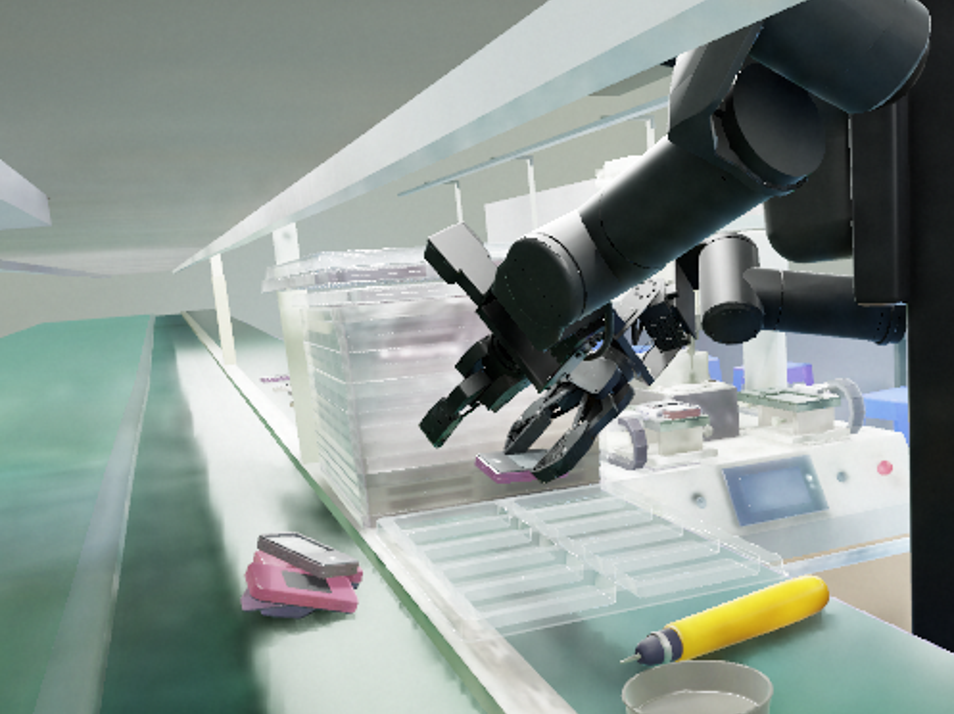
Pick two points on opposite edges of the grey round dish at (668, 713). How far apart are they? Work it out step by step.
Actual span ≈ 9.8 cm
Opposite edges: (625, 706), (769, 706)
Apparent span = 769 - 625 = 144 px
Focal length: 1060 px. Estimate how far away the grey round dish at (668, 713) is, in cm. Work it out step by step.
Depth = focal length × actual span / apparent span = 1060 × 9.8 / 144 = 72.1 cm
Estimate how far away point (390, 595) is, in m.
1.153
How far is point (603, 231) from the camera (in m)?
0.769
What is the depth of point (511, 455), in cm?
127.3
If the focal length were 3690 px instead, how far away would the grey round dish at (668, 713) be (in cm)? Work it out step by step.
Depth = focal length × actual span / apparent span = 3690 × 9.8 / 144 = 251.1 cm
